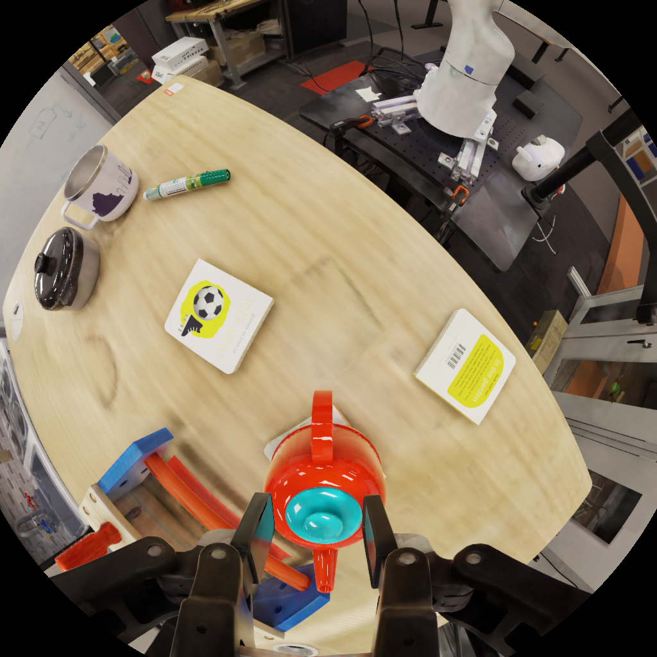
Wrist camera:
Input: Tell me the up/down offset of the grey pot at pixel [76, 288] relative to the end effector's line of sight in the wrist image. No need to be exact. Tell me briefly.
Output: The grey pot at pixel [76, 288] is 14 cm up.
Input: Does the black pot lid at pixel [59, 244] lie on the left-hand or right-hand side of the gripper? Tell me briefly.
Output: It's left for the black pot lid at pixel [59, 244].
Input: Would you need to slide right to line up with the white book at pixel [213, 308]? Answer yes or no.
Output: no
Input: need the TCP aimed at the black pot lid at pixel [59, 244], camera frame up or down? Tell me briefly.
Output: It's up.
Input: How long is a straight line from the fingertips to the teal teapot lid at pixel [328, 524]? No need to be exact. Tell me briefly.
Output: It's 7 cm.
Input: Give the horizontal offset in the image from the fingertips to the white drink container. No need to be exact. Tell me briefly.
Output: It's 29 cm to the left.
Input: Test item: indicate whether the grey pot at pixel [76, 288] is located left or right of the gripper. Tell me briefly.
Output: Left, I think.
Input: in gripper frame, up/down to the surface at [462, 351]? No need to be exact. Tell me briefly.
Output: 6 cm up in the wrist view.
